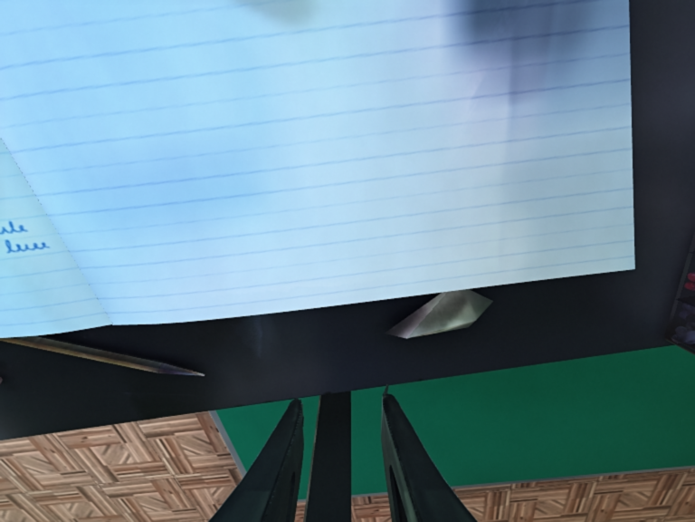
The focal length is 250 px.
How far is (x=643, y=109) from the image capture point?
0.375 feet

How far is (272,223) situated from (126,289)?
73 mm

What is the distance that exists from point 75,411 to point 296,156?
26.2cm

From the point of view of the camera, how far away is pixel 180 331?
0.531ft

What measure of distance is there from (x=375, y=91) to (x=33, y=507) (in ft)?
6.287

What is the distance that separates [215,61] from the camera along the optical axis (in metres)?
0.077

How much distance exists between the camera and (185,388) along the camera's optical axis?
0.591 feet

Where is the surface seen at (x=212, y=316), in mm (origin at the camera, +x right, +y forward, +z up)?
(-60, 112, -25)

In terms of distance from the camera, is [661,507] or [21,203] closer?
[21,203]

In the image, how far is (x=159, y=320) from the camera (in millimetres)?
113

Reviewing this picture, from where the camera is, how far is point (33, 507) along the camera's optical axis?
1.025 meters

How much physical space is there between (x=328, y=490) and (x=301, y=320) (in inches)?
10.90

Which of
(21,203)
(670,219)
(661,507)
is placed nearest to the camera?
(21,203)

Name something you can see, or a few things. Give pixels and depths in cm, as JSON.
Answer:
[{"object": "pencil", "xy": [137, 362], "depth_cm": 16.4}, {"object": "silver-grey angular scrap", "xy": [458, 313], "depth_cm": 14.0}]

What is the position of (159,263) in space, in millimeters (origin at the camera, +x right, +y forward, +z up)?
(-77, 102, -1)

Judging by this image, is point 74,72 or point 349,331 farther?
point 349,331

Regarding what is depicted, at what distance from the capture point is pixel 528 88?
0.274ft

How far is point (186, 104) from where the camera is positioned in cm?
8.1
